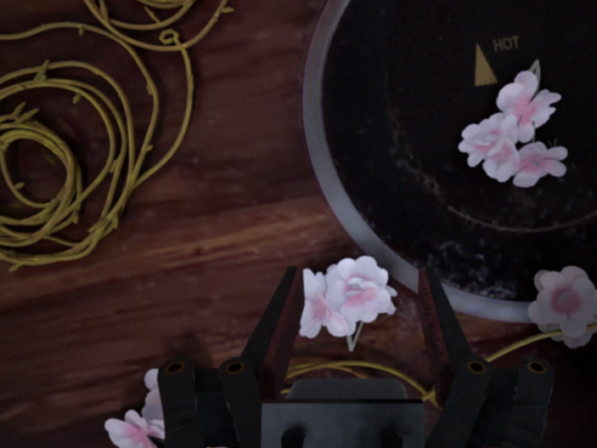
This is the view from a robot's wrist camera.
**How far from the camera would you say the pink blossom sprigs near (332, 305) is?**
0.256 metres

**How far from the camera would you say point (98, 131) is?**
0.321 metres

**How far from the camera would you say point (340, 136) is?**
0.285 metres

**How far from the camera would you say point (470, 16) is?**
0.269 metres

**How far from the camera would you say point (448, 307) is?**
0.165 metres

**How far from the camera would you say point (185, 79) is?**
0.310 metres

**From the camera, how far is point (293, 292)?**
0.190 metres

